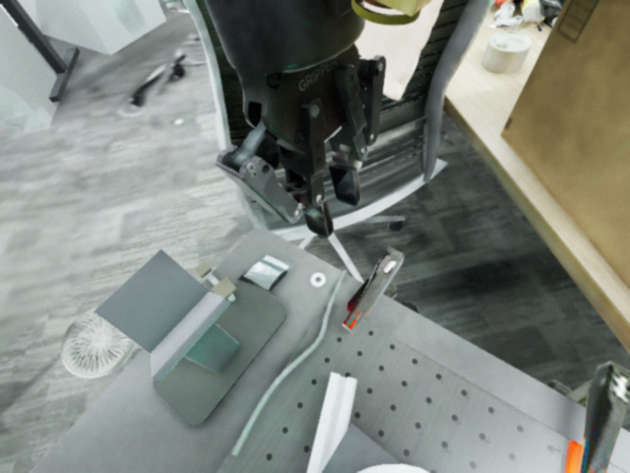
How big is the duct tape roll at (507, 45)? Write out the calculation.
True size ≈ 10.2 cm
Opposite edges: (499, 74), (514, 30)
Size in pixels = sqrt((514 - 499)^2 + (74 - 30)^2) = 46 px
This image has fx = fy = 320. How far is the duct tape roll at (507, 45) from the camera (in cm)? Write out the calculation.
Depth = focal length * true size / size in pixels = 320 * 10.2 / 46 = 71.0 cm
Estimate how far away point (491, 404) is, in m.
0.298
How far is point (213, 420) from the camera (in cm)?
32.6
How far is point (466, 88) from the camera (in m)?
0.662
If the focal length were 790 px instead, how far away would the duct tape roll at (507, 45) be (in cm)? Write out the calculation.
Depth = focal length * true size / size in pixels = 790 * 10.2 / 46 = 175.2 cm
